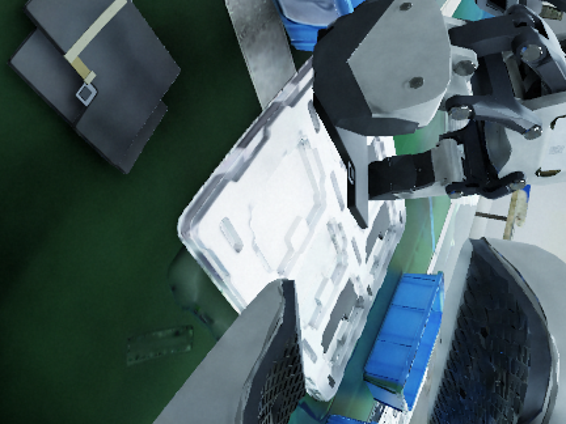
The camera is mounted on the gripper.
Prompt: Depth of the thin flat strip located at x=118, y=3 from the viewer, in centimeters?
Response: about 17.1 cm

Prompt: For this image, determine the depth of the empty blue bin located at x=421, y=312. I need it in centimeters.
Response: about 59.9 cm

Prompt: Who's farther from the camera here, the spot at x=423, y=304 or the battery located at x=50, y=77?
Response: the spot at x=423, y=304

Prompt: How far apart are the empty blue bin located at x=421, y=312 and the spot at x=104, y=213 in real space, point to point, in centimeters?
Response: about 51.3 cm

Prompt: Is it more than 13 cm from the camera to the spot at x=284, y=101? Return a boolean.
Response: true

